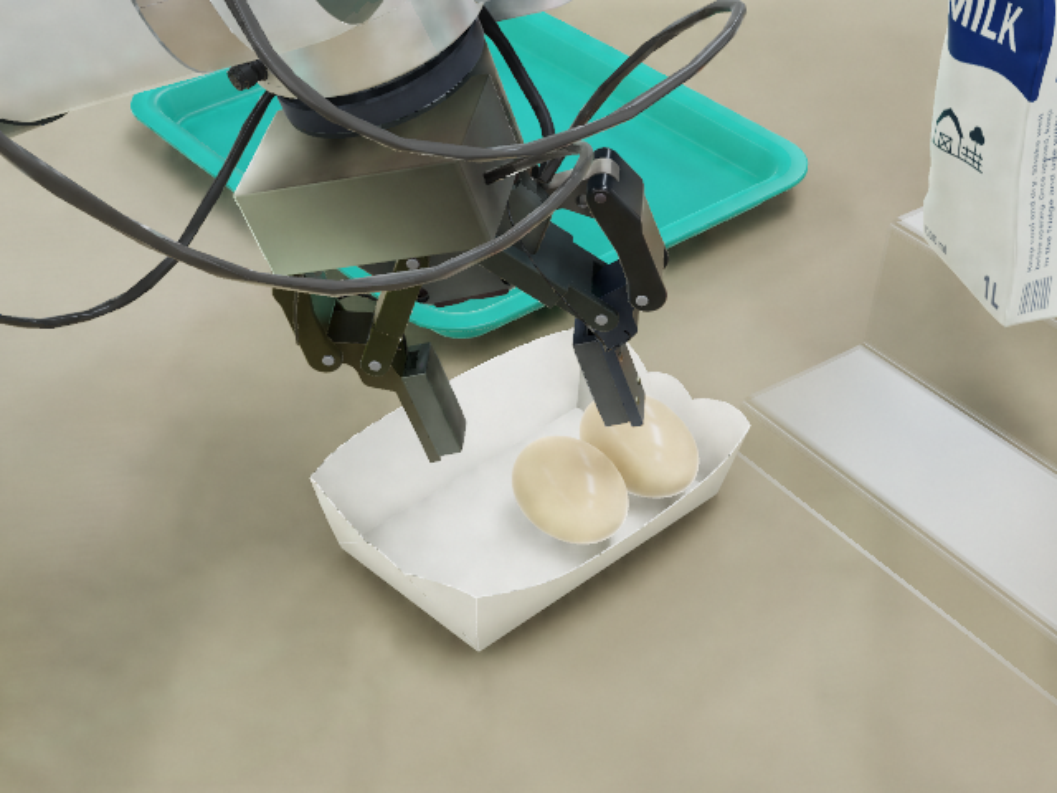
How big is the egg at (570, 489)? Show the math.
True span ≈ 5.0 cm
Edges: (511, 489), (625, 489)
Apparent span = 625 - 511 = 114 px
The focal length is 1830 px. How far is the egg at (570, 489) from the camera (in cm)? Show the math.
Depth = focal length · true span / apparent span = 1830 · 5.0 / 114 = 80.3 cm
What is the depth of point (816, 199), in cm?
101.2
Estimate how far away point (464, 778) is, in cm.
68.5
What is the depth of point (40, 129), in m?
1.097
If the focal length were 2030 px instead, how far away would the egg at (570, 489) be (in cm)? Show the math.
Depth = focal length · true span / apparent span = 2030 · 5.0 / 114 = 89.0 cm
